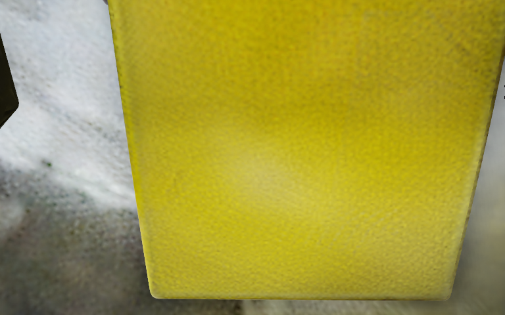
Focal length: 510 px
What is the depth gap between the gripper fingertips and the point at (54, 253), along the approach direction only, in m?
0.02m forward.
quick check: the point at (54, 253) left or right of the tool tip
Left, no doubt.
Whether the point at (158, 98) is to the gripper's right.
no
